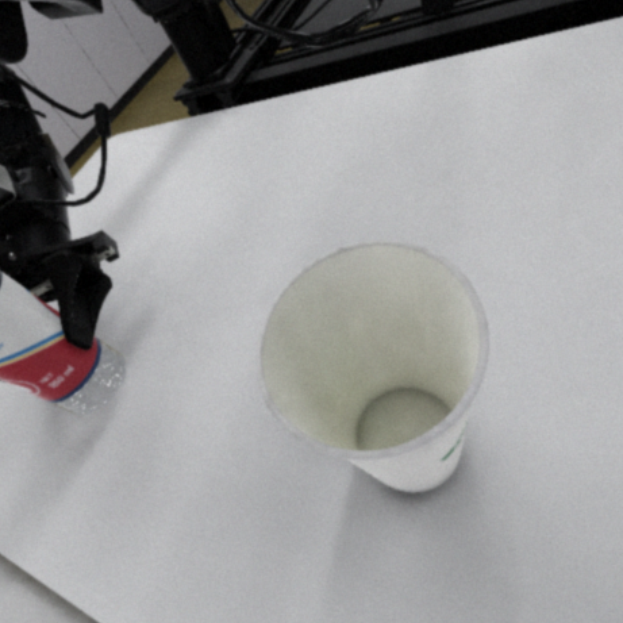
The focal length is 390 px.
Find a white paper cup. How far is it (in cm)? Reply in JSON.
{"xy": [392, 352], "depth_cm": 21.3}
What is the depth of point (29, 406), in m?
0.38
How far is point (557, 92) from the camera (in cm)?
35.4
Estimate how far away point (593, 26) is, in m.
0.39
